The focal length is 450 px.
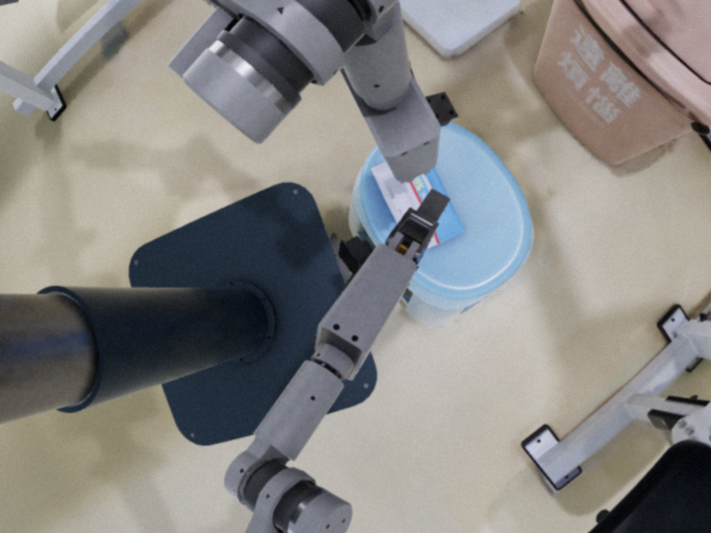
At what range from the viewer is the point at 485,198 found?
0.75 metres

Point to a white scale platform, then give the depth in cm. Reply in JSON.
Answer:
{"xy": [443, 2], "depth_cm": 111.8}

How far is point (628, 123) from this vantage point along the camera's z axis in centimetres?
84.8

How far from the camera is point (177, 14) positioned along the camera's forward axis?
136.1cm

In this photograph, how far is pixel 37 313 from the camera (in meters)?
0.37

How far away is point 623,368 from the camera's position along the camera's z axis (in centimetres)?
109.7

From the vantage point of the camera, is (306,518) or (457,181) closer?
(306,518)

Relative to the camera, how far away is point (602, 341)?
1.11 m

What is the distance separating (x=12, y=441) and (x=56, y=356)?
167.4 centimetres

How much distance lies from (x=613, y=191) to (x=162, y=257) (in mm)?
1225

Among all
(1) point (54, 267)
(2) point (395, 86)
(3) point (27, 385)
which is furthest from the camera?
(1) point (54, 267)

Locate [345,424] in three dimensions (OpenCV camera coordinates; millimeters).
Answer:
(-26, 442, 1210)

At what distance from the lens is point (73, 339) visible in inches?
16.00

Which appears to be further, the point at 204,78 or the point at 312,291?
the point at 312,291

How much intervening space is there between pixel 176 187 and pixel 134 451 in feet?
2.94

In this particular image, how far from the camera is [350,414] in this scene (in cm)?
120.9

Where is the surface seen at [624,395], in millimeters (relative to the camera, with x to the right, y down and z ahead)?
(718, 355, 1028)

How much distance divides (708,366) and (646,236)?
18.20 inches
